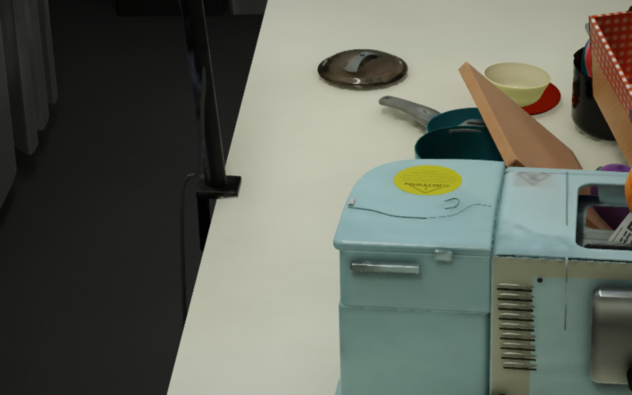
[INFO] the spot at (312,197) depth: 2.28 m
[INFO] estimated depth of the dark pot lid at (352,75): 2.55 m
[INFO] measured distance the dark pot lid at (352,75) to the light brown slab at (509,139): 0.47 m
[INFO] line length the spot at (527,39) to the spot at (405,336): 0.97 m
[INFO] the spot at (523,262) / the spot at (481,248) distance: 0.04 m
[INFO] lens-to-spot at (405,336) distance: 1.78 m
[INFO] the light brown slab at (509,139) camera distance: 2.11 m
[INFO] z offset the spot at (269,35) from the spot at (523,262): 0.97 m
